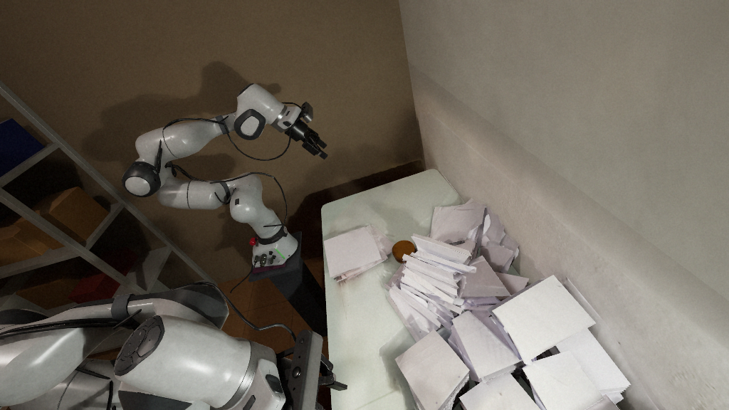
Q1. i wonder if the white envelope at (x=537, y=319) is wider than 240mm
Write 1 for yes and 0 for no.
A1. 0

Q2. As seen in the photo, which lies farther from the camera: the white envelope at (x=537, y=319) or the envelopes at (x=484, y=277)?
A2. The envelopes.

